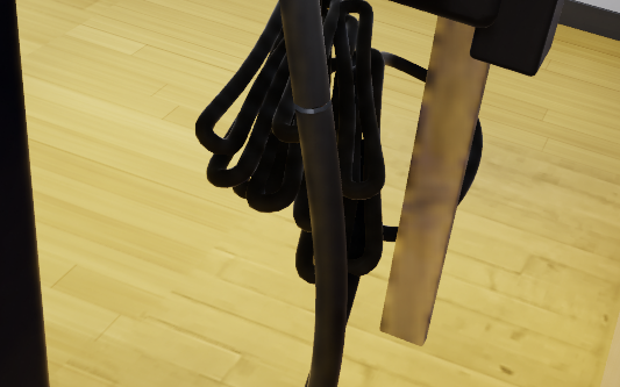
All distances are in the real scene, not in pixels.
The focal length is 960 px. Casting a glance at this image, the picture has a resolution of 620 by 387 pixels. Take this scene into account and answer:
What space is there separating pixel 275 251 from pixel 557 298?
0.428 metres

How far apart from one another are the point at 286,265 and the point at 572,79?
0.913 metres

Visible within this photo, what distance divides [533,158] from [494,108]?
0.593 ft

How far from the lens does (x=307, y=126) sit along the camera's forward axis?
0.139m

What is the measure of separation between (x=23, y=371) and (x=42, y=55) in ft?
5.453

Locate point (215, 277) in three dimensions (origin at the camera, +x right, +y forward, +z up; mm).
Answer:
(-132, 1377, -119)

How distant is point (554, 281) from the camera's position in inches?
56.49

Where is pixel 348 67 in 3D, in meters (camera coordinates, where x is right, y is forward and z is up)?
(0.013, 0.318, 0.042)

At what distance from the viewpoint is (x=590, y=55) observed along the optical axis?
6.955 feet

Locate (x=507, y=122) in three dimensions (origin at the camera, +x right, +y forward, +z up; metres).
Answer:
(0.382, 1.827, 0.138)

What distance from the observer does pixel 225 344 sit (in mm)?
1267

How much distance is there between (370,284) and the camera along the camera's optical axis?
4.571ft

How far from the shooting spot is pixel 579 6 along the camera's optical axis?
220.0 centimetres

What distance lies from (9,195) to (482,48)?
124mm

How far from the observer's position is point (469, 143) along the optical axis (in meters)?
0.265

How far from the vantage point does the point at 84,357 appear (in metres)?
1.229

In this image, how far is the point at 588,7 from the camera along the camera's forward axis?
7.196 ft
